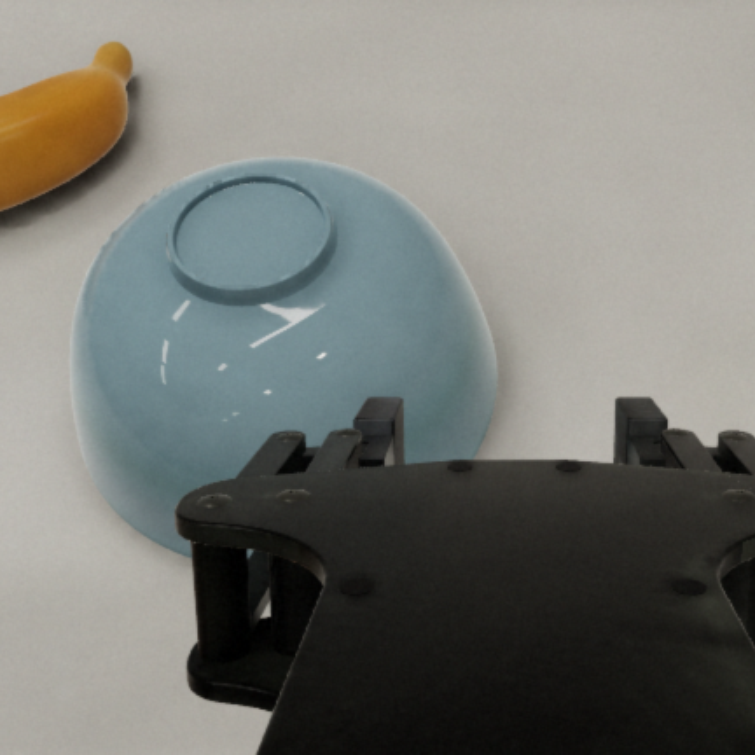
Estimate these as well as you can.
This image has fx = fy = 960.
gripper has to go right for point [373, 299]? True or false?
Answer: False
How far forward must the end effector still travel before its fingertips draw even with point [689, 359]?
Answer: 15.5 cm
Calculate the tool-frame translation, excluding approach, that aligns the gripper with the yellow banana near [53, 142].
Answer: 17.5 cm left, then 6.5 cm up
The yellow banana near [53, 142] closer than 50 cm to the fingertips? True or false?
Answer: True
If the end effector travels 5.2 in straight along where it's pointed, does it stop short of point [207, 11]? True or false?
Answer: True
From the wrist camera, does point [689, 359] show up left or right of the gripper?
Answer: Right
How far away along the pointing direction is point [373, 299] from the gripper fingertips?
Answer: 9.0 cm
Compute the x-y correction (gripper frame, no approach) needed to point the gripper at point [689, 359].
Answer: 6.8 cm right, then 1.3 cm down
